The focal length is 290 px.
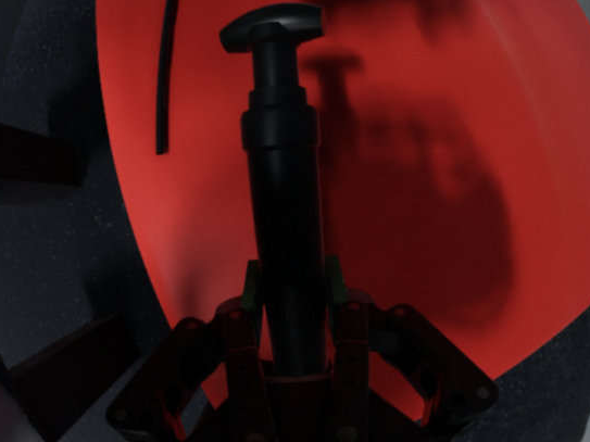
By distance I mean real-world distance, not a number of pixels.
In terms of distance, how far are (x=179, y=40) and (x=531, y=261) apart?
1.311 ft

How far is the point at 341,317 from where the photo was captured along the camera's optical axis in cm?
10.9

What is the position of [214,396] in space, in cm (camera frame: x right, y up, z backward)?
(-7.4, -15.9, -21.9)

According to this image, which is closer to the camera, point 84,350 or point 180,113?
point 180,113

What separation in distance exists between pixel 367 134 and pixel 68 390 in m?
0.65

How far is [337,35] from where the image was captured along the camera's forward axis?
21.1cm

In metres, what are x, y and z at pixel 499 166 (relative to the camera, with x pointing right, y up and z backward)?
(0.189, 0.053, -0.215)

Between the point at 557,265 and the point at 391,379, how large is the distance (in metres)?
0.23

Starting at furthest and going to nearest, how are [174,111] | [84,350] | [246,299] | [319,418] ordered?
[84,350]
[174,111]
[246,299]
[319,418]

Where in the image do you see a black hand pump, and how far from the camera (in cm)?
(295,178), 11.4 cm

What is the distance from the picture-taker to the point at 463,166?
0.706 ft

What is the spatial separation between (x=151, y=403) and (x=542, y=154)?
1.195 feet

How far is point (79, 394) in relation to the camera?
1.257ft

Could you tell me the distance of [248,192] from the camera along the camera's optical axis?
0.703ft

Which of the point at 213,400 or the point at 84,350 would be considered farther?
the point at 84,350

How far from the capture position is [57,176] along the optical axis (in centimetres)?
54.2

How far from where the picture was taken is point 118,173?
0.21m

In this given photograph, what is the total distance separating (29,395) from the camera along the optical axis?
0.27 m
